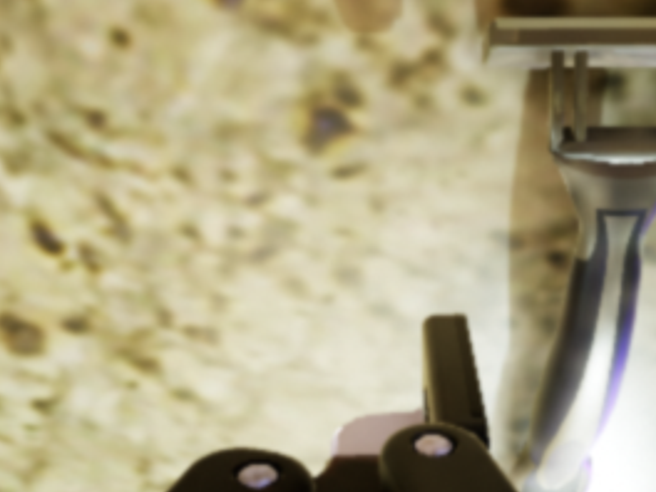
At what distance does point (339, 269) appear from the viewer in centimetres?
19.6

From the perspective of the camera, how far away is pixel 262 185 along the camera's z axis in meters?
0.182

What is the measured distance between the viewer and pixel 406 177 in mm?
180

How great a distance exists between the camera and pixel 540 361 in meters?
0.212

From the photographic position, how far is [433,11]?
0.158 meters

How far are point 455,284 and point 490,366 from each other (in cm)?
2.4

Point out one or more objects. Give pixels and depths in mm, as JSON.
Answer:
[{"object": "razor", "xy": [624, 165], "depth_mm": 155}]

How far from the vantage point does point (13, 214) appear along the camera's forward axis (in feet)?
0.615

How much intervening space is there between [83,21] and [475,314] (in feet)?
0.289

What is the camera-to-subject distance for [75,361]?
214 mm

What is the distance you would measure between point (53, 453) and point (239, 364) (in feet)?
0.162

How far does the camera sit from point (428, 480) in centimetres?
11.5

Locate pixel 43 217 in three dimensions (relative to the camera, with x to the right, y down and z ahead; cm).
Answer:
(-4.7, -0.5, 18.8)

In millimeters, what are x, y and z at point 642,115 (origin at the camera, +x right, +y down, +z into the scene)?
(49, -20, 170)
